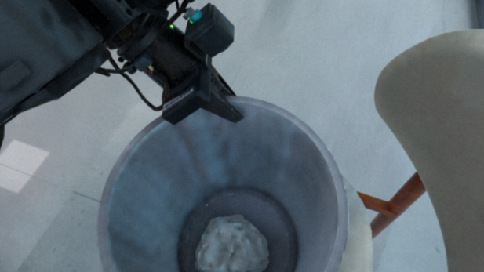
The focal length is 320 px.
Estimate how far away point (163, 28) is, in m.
0.28
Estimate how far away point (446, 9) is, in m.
1.55
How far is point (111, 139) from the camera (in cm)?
114.1
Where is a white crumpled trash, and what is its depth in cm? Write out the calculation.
Location: (222, 245)
Edges: (196, 248), (267, 248)
Apparent size = 267 - 196 = 71 px
Real size ≈ 9.7 cm
Depth = focal length * real size / apparent size = 320 * 9.7 / 71 = 43.7 cm
